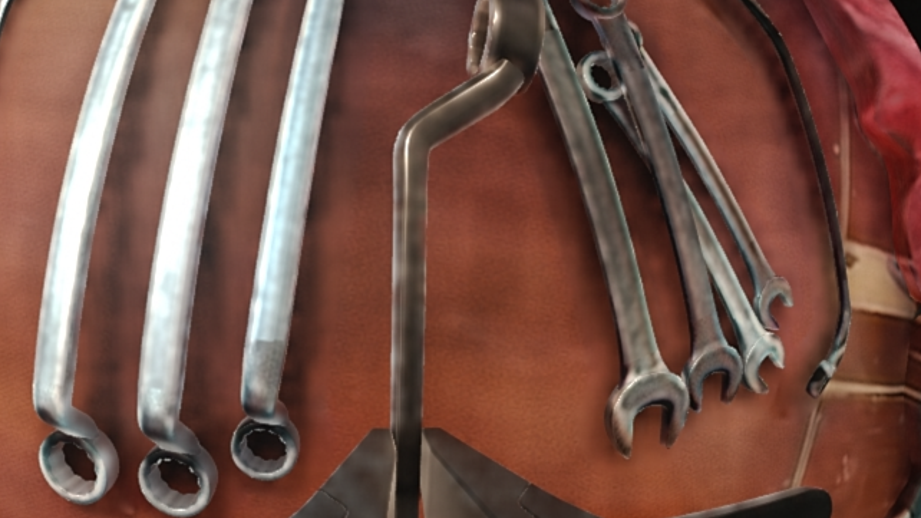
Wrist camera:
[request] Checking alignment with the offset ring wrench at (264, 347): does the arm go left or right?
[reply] left
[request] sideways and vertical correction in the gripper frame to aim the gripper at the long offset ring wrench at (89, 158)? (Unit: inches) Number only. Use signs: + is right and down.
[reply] -3.2, -2.5
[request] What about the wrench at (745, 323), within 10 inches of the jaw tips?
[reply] yes
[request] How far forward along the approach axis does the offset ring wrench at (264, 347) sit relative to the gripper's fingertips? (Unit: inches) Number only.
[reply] 0.9
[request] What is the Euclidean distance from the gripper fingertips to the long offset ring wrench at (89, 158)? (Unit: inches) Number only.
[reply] 4.3
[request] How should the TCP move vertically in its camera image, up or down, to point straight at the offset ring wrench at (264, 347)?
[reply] up
